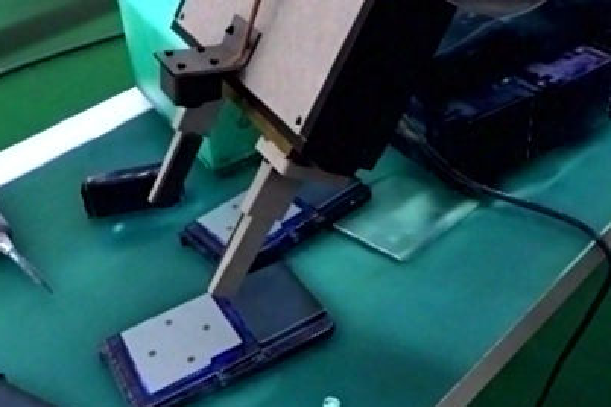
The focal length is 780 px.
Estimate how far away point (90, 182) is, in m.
0.54
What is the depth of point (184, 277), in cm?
49.9
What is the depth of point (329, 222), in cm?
52.3
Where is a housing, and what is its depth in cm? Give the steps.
Position in the image: (274, 301)
Edges: (118, 385), (312, 295)
Span in the image = √((312 - 118)² + (385 - 295)²) = 214 px
True span ≈ 11.7 cm
Depth = focal length × true span / span in the image = 780 × 11.7 / 214 = 42.6 cm
